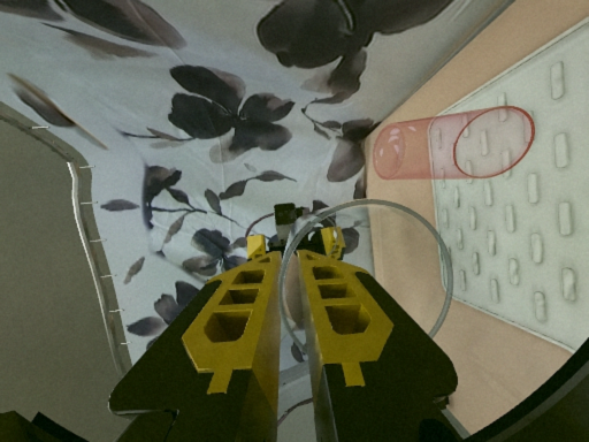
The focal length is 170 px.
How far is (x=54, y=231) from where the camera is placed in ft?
3.443

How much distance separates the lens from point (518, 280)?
213 millimetres

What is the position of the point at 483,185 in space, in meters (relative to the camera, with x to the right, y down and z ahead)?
(0.256, -0.047, 0.235)

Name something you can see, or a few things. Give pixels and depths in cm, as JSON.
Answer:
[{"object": "transparent pink cup", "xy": [405, 147], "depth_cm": 18.2}]

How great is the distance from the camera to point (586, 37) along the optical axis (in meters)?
0.151

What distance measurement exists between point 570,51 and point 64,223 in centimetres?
196.1

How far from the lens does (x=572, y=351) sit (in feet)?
0.581

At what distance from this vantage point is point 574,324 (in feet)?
0.576

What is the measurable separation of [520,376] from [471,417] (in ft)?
0.493

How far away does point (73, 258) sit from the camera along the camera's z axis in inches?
44.34

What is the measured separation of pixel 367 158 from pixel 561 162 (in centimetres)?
37.3

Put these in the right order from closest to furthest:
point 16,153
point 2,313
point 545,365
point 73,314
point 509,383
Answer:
1. point 545,365
2. point 509,383
3. point 2,313
4. point 16,153
5. point 73,314

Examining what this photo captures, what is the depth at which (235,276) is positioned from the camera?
0.068 meters

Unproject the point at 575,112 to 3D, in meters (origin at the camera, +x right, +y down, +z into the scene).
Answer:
(0.260, -0.100, 0.161)

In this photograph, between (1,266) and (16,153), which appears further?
(16,153)

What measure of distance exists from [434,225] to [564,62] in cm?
22.3

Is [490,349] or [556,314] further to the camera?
[490,349]

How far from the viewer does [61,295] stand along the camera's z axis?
3.434 ft
